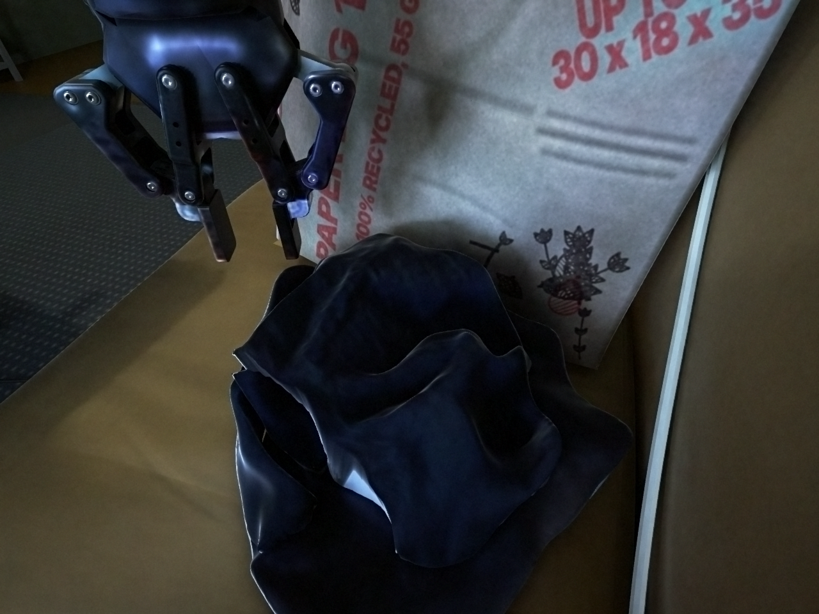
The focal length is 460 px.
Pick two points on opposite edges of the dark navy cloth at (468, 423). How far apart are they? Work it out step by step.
Physical size: about 20.8 cm
Endpoints: (236, 423), (625, 423)
Size in the image = 625 - 236 = 389 px
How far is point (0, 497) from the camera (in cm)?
29.1
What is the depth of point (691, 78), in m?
0.231
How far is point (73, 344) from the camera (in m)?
0.416
